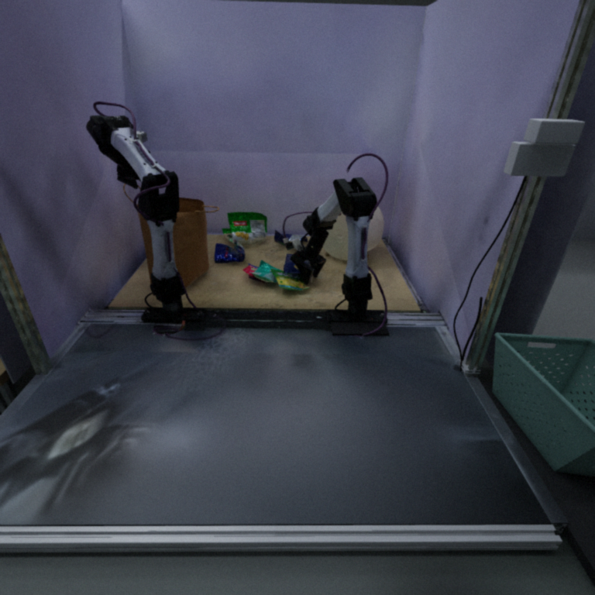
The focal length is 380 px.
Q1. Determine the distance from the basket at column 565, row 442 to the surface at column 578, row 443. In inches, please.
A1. 1.4

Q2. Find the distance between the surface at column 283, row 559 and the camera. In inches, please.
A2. 26.2

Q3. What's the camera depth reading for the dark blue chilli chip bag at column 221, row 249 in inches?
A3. 65.1

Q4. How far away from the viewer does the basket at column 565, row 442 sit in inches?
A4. 29.7

